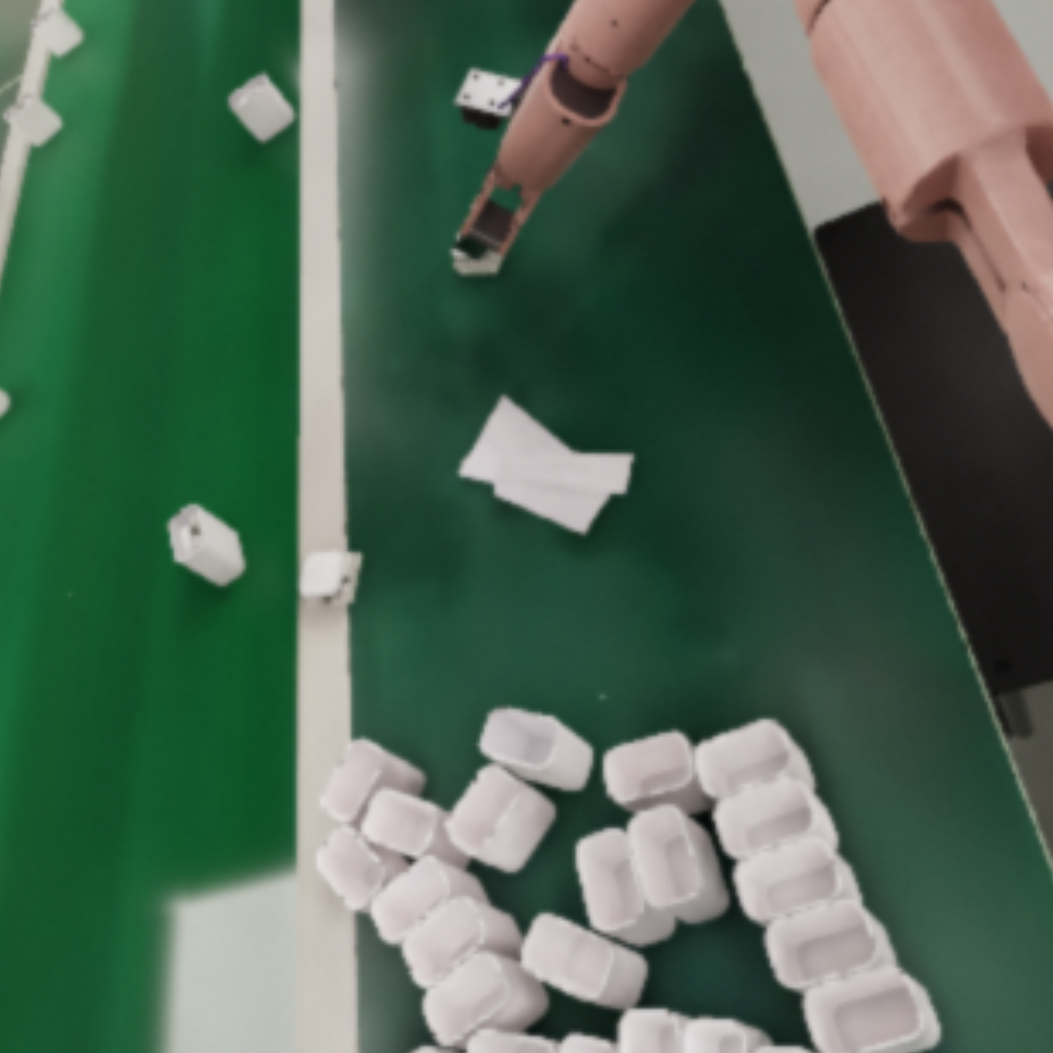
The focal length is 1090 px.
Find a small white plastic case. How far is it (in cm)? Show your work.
Location: (489, 816)
Opposite edges: (475, 858), (524, 784)
Span in pixels = √((524 − 475)² + (858 − 784)²) = 89 px
True span ≈ 4.3 cm
Depth = focal length × true span / span in pixels = 1090 × 4.3 / 89 = 52.7 cm
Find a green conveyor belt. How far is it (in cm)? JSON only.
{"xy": [141, 802], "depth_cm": 73.8}
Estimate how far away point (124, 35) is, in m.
1.361
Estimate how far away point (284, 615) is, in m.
0.758
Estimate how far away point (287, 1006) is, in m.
0.613
